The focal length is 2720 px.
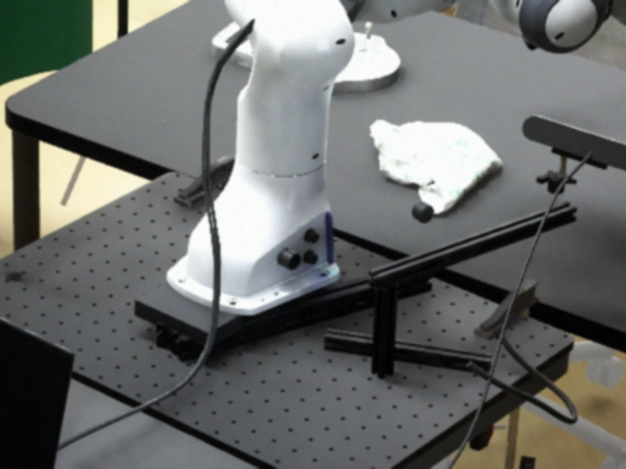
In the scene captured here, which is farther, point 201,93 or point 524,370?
point 201,93

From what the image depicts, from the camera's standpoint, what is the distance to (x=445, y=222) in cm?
362.8

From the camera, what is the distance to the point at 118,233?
352.7 centimetres

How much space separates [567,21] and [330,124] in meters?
0.692

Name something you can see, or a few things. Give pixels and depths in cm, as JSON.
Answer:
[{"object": "towel", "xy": [470, 158], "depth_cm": 371.9}]

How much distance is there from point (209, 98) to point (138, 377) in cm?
34.0

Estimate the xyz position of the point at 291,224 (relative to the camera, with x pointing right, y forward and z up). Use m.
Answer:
(-0.026, 3.286, 0.012)

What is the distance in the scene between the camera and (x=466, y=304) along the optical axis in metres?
3.400

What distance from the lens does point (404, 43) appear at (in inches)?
162.34

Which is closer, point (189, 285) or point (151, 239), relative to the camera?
point (189, 285)

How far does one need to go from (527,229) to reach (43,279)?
61.5 cm

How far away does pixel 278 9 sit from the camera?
3141 millimetres

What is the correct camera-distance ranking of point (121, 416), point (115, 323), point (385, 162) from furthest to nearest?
point (385, 162) > point (115, 323) > point (121, 416)

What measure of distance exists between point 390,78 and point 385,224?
428 millimetres

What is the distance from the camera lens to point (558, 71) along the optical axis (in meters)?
4.064

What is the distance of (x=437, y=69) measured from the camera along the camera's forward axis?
13.279 ft

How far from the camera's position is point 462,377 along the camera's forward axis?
10.655 ft

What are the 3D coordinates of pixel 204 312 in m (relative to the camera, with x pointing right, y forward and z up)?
(-0.131, 3.266, -0.093)
